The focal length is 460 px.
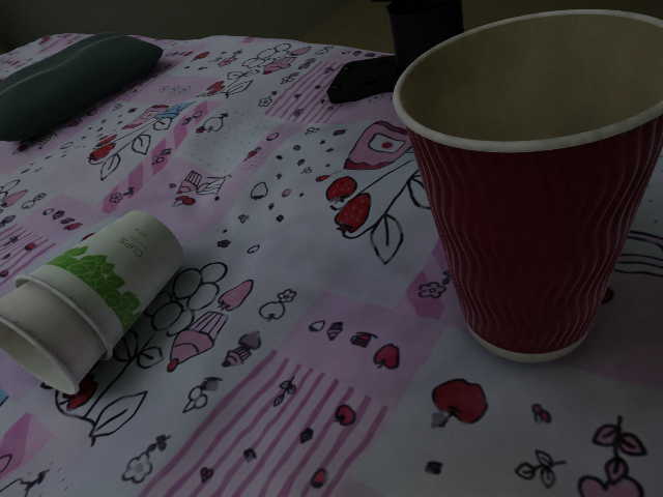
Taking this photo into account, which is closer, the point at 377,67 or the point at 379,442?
the point at 379,442

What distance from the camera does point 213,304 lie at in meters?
0.306

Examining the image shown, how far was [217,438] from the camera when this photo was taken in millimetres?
234

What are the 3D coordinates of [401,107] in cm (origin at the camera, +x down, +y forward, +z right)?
(-4.7, 15.0, 2.3)

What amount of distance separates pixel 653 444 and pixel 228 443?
0.186 metres

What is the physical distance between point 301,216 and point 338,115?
136mm

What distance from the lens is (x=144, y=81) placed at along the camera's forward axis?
0.642 meters

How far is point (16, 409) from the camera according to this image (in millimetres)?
287

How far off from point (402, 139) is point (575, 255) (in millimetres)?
245

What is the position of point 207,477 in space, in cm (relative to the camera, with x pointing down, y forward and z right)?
(11.1, 22.0, -6.0)

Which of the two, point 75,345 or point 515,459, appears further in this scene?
point 75,345

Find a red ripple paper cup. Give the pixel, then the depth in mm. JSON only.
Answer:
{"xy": [513, 205], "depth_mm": 139}

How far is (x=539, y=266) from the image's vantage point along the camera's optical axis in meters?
0.158

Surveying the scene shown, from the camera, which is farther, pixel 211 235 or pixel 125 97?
pixel 125 97

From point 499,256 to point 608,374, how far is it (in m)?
0.089

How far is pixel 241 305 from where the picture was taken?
0.952ft

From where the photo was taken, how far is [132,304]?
28.8cm

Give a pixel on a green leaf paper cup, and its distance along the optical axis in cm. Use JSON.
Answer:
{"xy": [118, 287], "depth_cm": 27.9}

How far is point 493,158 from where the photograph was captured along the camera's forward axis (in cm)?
12.8
